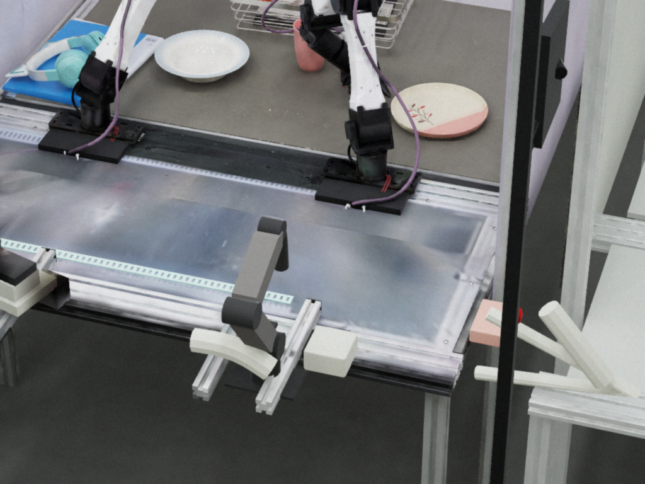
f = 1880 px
The cream plate near (458, 101) and the white plate near (187, 57) are 0.63 m apart.
Going straight from the turquoise headphones near (77, 60) to the metal wire dish rack near (385, 17) covers 0.69 m.
The camera's distance to the white plate near (187, 57) comes out to 4.26 m.
The direct distance between point (274, 188) and point (437, 66) works out to 0.61 m.
Point (255, 116) appears at a camera distance of 4.08 m.
The turquoise headphones near (77, 60) lie at roughly 4.09 m from the camera.
